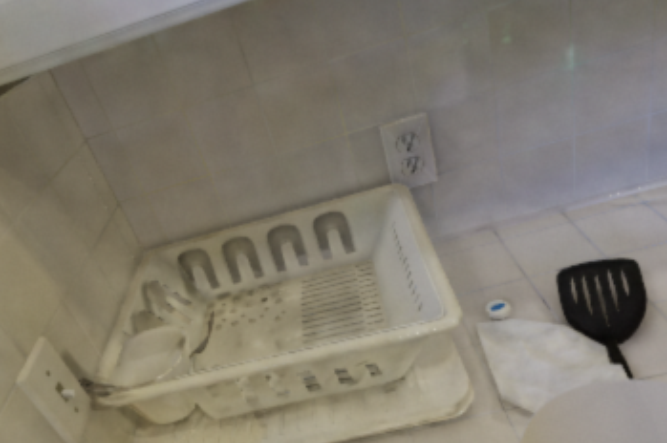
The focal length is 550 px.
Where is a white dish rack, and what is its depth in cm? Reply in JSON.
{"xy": [323, 298], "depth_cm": 85.0}
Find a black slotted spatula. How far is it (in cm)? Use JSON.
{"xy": [574, 314], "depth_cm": 68.4}
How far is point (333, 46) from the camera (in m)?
0.771
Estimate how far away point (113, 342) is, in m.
0.738
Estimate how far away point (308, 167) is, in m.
0.867
